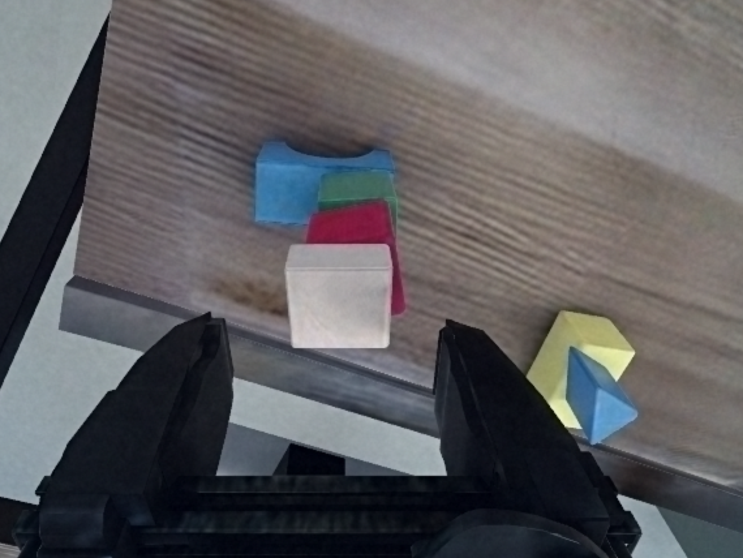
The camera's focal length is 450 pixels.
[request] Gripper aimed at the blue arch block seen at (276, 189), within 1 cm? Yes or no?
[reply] no
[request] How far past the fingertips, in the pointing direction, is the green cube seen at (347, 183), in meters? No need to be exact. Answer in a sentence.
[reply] Ignoring sideways offset, the green cube seen at (347, 183) is ahead of the fingertips along the gripper's pointing direction by 0.08 m.
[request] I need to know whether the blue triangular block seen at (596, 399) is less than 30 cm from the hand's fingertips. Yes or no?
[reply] yes
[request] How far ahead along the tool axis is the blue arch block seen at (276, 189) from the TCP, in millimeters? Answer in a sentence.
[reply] Looking down the gripper's axis, the fingertips are behind the blue arch block seen at (276, 189) by 93 mm.
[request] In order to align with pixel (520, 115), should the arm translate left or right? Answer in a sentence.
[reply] Aligning the TCP with pixel (520, 115) requires a shift to the right.
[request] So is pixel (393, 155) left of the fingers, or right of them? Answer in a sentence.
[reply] In the photo, pixel (393, 155) is found to the right of the gripper.
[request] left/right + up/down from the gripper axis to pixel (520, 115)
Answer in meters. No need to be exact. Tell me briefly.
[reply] Move 0.09 m right and 0.04 m up.
